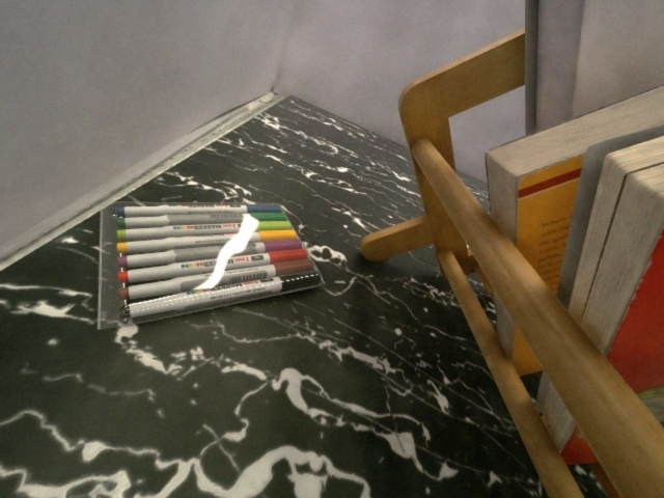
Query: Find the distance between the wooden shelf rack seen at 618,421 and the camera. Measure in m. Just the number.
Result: 0.059
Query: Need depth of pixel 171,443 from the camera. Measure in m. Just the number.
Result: 0.123
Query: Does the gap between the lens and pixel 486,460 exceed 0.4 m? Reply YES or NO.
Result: NO
